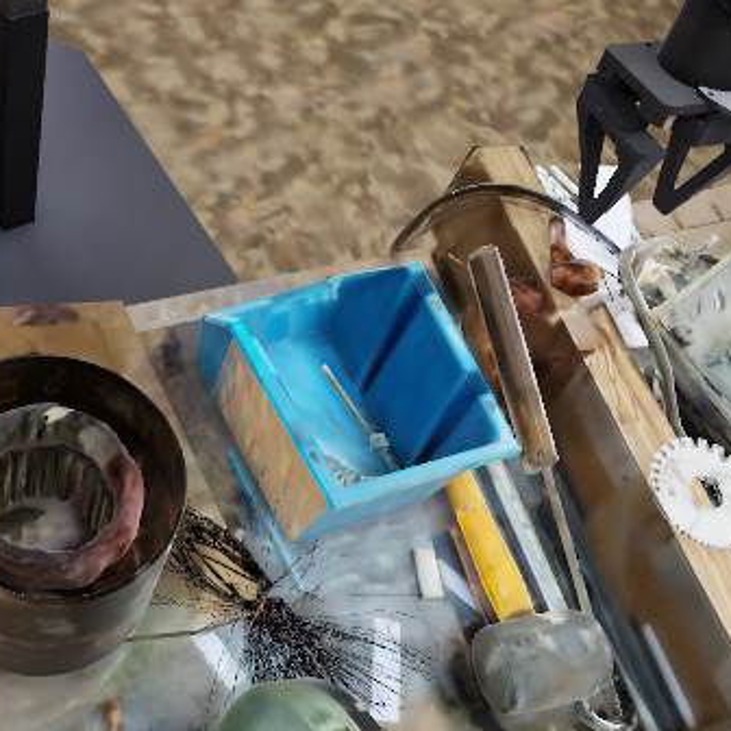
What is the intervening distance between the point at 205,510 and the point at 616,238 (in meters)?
0.464

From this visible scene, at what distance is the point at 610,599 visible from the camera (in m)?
0.731

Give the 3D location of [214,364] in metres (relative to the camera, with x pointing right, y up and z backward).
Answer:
(-0.112, 0.000, -0.708)

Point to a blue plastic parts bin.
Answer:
(386,312)

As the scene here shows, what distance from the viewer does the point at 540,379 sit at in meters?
0.771

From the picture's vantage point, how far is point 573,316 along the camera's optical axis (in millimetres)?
748

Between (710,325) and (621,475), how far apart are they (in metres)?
0.171

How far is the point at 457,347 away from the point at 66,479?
277 mm

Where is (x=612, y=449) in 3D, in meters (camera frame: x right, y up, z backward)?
(0.166, -0.062, -0.713)

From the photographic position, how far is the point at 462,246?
2.748 feet

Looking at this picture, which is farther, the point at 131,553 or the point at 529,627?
the point at 529,627

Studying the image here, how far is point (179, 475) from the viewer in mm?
532

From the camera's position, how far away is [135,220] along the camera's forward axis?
4.719 feet

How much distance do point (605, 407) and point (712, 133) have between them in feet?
0.604

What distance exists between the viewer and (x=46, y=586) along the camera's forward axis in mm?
496

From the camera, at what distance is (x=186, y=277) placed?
1.414 m

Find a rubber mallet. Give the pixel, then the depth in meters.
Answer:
[551, 660], 0.637 meters
